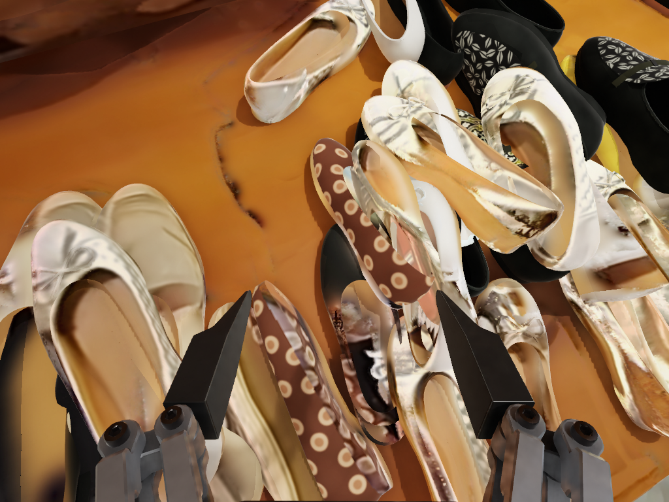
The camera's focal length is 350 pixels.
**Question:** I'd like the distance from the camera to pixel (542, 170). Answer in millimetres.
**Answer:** Roughly 363 millimetres.

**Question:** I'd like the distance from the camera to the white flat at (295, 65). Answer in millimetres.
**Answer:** Roughly 447 millimetres.

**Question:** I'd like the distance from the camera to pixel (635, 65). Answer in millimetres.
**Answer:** Roughly 398 millimetres.

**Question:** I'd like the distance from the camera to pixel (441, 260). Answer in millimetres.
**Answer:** Roughly 316 millimetres.

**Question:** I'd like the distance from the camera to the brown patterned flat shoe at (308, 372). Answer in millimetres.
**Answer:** Roughly 308 millimetres.

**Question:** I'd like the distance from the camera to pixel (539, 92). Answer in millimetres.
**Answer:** Roughly 349 millimetres.

